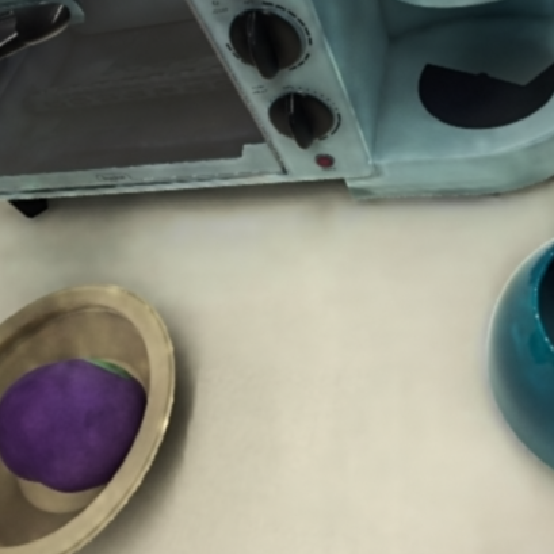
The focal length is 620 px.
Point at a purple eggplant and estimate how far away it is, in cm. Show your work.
Location: (86, 434)
Opposite edges: (1, 397), (132, 444)
Size in pixels = √((132 - 1)² + (444 - 397)²) = 139 px
True size ≈ 7.2 cm
Depth = focal length · true size / size in pixels = 620 · 7.2 / 139 = 32.1 cm
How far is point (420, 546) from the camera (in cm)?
28.2
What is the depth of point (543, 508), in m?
0.277
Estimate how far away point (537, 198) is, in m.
0.370
